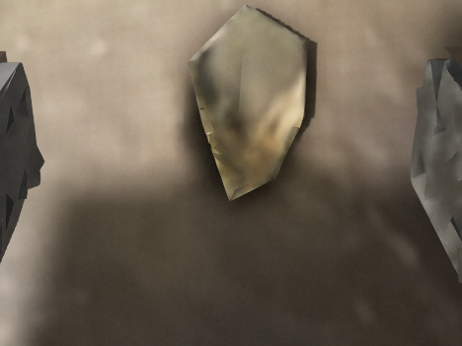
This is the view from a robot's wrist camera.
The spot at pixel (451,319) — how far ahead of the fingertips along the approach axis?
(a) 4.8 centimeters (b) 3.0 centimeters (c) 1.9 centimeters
(b)
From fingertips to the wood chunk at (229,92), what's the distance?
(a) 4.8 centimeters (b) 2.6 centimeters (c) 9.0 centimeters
(a)
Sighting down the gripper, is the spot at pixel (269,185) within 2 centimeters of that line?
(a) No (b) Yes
(a)
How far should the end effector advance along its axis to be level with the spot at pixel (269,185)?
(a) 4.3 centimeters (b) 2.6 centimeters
(a)
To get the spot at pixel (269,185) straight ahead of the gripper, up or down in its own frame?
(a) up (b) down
(b)
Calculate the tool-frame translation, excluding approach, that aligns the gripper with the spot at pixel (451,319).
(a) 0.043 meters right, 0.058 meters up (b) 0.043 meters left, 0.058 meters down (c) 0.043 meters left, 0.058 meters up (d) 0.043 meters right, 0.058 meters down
(d)
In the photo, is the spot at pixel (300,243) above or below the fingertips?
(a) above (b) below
(b)
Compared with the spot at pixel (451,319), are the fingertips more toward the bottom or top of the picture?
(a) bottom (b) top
(b)
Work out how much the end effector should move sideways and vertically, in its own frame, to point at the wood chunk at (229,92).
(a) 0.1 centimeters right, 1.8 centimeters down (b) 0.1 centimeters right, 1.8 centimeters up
(a)
